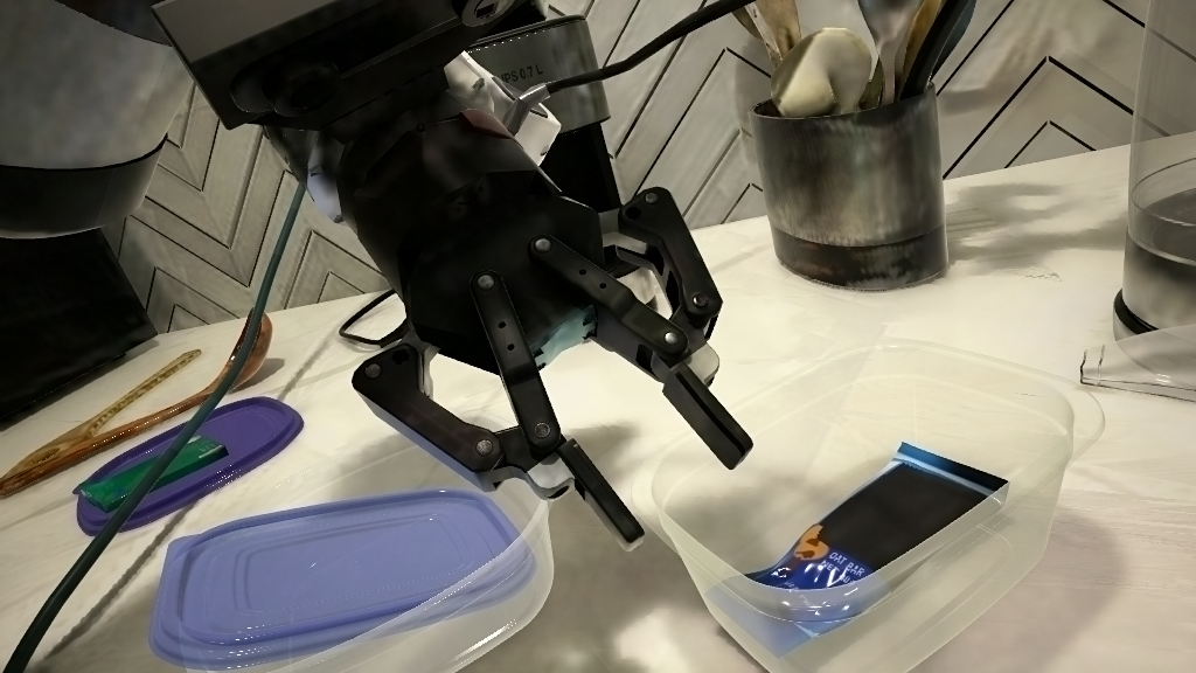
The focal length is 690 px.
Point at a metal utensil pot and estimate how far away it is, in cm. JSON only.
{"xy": [857, 198], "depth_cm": 49.8}
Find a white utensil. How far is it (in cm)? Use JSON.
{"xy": [821, 85], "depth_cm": 52.9}
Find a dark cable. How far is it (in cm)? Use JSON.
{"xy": [118, 520], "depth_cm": 42.4}
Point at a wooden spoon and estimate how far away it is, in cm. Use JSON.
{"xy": [197, 399], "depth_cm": 71.1}
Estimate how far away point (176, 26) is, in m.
0.180
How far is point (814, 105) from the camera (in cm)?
53.3
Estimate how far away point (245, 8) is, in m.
0.185
